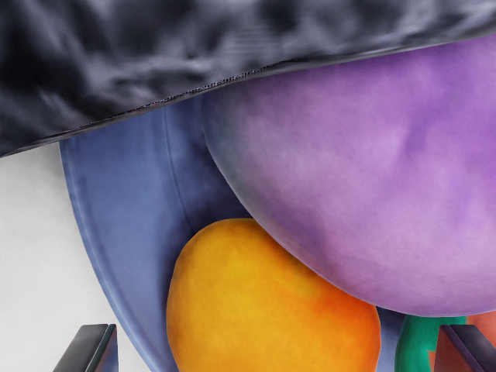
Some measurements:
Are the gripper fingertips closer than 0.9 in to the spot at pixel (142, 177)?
No.
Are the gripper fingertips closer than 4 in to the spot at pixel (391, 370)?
Yes.
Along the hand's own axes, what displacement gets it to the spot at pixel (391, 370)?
1.6 in right, 1.5 in down, 1.6 in forward.
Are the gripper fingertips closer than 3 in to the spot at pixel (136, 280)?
Yes.
